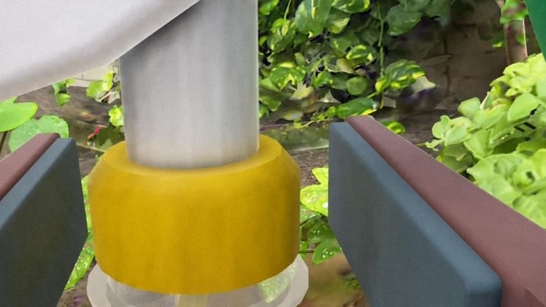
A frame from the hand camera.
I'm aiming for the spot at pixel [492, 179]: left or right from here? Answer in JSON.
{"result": "right"}
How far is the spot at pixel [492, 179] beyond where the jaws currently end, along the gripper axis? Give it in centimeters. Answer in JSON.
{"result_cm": 32.6}
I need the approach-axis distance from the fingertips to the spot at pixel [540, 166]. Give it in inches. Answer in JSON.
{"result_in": 12.5}
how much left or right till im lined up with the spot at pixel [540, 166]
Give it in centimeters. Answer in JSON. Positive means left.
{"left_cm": -25.1}
